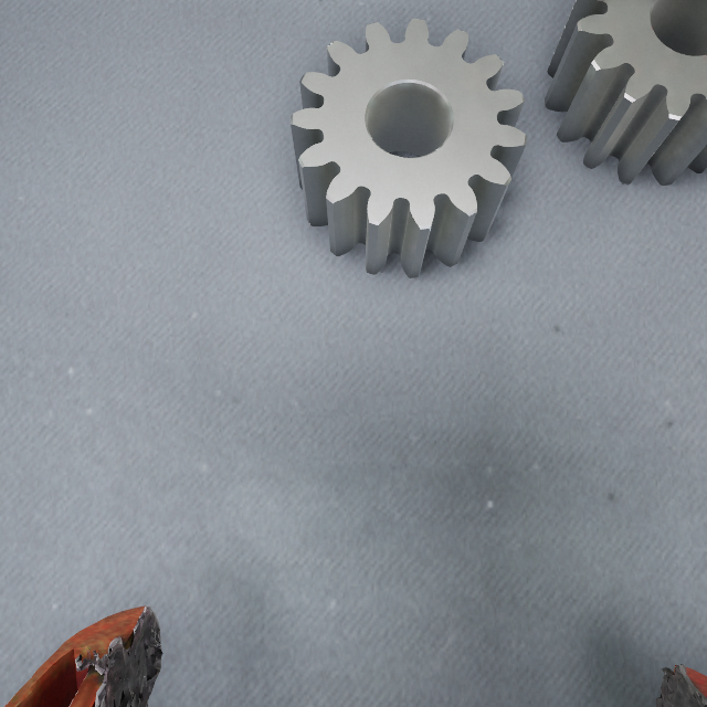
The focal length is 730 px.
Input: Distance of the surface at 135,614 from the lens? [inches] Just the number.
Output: 3.5
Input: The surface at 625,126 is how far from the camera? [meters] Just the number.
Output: 0.143
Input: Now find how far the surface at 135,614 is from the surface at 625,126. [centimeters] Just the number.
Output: 12.2
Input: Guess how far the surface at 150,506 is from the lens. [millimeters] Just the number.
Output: 139
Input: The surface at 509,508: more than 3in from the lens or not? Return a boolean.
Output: True
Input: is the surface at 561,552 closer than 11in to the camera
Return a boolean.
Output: True
